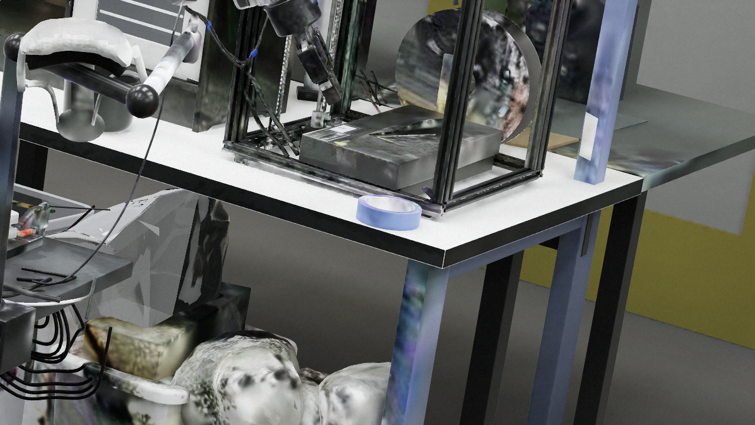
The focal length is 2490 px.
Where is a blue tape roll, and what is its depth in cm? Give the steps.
Position in the image: (397, 209)
Endpoints: (356, 208), (420, 217)
Size in the image = sqrt((420 - 356)**2 + (217 - 208)**2) = 65 px
True size ~ 10.0 cm
Depth = focal length * true size / size in the image = 2490 * 10.0 / 65 = 383.1 cm
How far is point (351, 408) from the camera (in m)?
3.936
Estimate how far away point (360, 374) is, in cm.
398.0
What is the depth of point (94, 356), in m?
4.137
